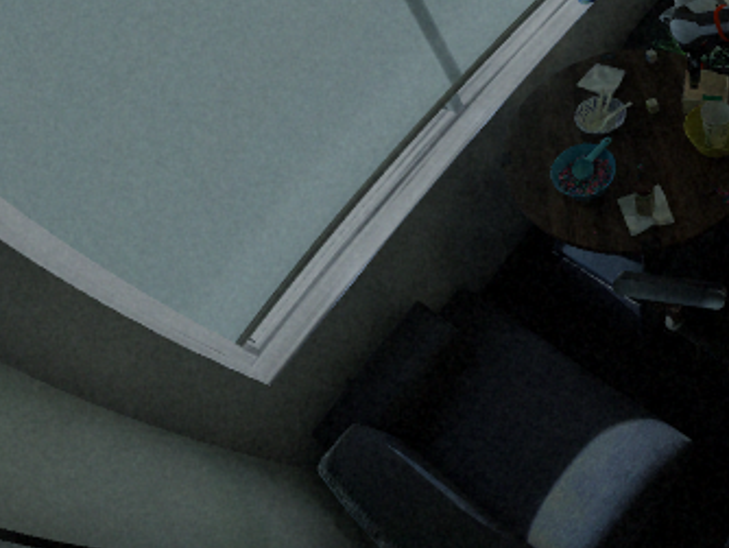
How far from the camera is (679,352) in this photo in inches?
69.13

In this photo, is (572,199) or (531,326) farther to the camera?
(531,326)

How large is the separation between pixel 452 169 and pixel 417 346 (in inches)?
26.65

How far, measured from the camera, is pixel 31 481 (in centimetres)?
87.9

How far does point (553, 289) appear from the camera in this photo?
2222 millimetres

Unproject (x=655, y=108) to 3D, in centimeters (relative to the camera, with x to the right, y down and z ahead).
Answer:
(81.3, -47.2, 115.9)

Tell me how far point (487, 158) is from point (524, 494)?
4.279ft

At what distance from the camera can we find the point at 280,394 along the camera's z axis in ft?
6.00

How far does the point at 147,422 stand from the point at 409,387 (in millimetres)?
923

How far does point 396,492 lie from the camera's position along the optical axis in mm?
1402

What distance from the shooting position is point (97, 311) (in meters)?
1.25

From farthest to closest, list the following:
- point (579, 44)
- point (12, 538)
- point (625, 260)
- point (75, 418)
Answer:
point (579, 44)
point (625, 260)
point (75, 418)
point (12, 538)

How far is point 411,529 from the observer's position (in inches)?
51.93

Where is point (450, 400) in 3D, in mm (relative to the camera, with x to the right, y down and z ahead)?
(321, 495, 1852)

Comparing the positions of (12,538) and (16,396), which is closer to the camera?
(12,538)

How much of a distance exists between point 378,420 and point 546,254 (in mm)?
1224

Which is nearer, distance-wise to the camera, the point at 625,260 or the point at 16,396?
the point at 16,396

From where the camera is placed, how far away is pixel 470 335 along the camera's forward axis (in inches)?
76.52

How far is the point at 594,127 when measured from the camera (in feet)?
4.09

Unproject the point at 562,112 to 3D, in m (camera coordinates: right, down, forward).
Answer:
(0.592, -0.495, 1.354)

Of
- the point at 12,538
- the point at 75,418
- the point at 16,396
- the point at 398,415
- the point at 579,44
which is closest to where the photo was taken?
the point at 12,538

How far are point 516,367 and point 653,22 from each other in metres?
1.75

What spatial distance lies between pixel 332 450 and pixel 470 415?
541 mm
